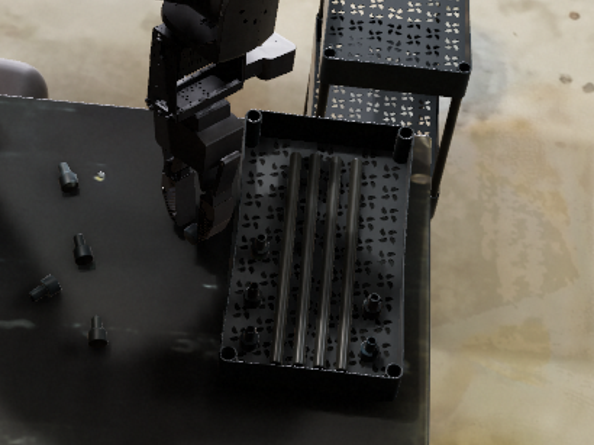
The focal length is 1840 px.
Report the depth value at the metallic grey pole at (344, 310).
Around 1.94 metres.
in the picture how much farther away point (94, 45) is than the black open tray at (258, 123)
Looks like 1.07 metres.
How far is point (23, 270) from me, looking through this camera?
I'd estimate 1.95 metres.
Could you work out the distance between the metallic grey pole at (344, 310) and the black open tray at (258, 123)?
I get 0.24 metres.
As seen in the photo, which lies farther from the camera: point (78, 345) or point (561, 350)?
Point (561, 350), by depth.
Point (78, 345) from point (561, 350), distance?
Roughly 1.12 metres in a straight line.
Find the distance between point (515, 184) and the camera.
About 3.00 metres.
How far away does point (136, 345) sit from the point where this was shot?
1.91 metres from the camera.
